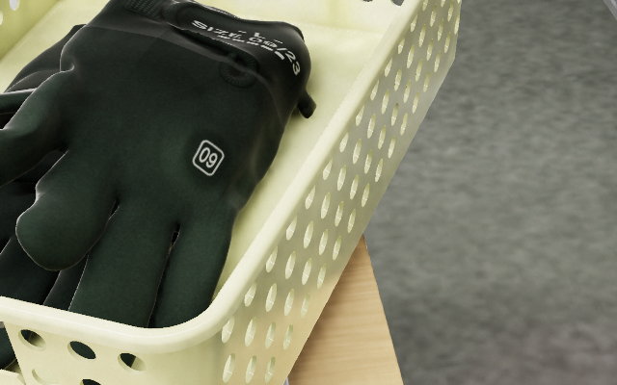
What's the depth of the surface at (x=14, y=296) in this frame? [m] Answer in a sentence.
The surface at (x=14, y=296) lies at roughly 0.467 meters from the camera.
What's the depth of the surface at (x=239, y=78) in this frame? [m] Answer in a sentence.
The surface at (x=239, y=78) lies at roughly 0.519 meters from the camera.
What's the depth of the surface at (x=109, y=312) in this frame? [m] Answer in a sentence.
The surface at (x=109, y=312) lies at roughly 0.442 meters from the camera.
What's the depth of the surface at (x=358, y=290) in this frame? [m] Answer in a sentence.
The surface at (x=358, y=290) lies at roughly 0.509 meters from the camera.
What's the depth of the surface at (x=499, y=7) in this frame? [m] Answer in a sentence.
The surface at (x=499, y=7) lies at roughly 1.817 meters from the camera.
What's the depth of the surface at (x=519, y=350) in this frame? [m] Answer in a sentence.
The surface at (x=519, y=350) lies at roughly 1.330 meters from the camera.
